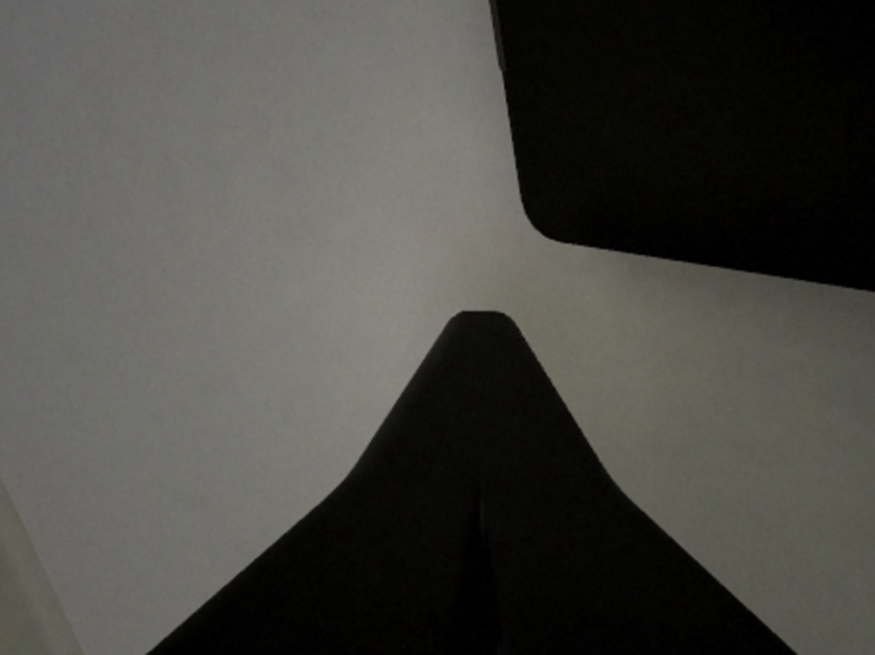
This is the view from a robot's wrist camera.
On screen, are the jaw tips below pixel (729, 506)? no
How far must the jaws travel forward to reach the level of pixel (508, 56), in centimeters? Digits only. 4.4
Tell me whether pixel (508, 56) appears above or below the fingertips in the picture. above
